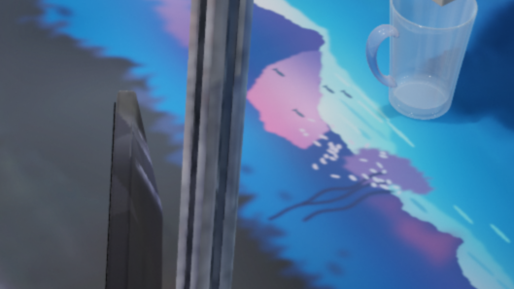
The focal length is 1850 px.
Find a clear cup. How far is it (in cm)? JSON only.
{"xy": [415, 27], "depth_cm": 186.3}
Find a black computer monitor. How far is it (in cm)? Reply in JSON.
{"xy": [137, 189], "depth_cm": 119.2}
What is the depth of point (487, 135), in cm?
193.3
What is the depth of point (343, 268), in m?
1.758
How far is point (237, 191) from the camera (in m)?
1.276
